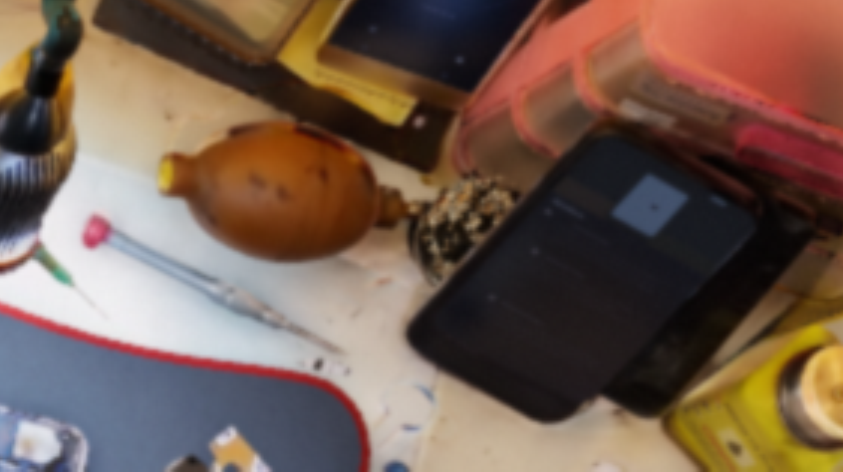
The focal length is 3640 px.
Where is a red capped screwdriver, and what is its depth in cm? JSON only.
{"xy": [103, 228], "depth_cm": 145.6}
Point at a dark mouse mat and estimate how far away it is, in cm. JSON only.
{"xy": [97, 389], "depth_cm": 144.9}
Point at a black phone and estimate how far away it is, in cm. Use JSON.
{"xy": [623, 261], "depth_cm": 142.2}
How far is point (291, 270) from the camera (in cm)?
149.1
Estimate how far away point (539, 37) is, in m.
1.463
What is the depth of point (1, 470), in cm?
142.5
